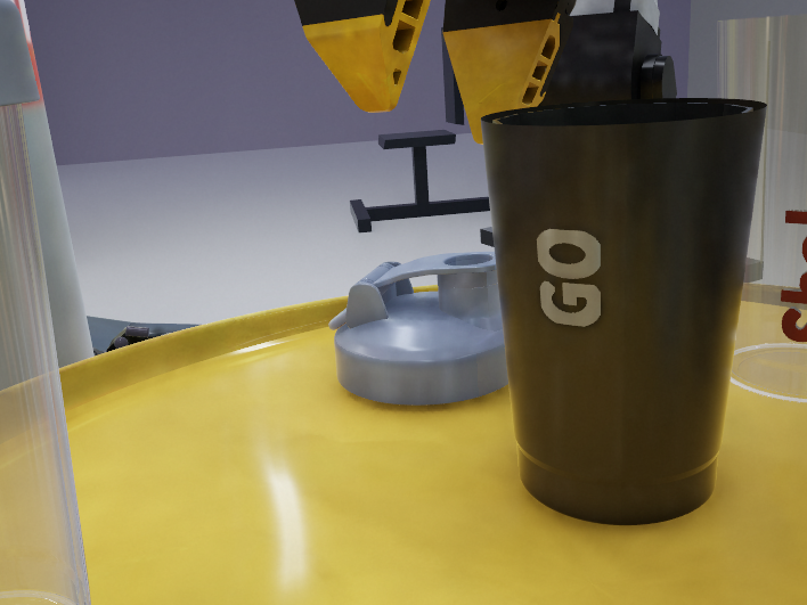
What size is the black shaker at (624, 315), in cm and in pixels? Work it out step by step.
Actual size ≈ 15.0 cm
Edge pixels: (624, 100), (624, 524)
Apparent size = 524 − 100 = 424 px
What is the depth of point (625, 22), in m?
0.510
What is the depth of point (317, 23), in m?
0.302
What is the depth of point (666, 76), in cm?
52.0
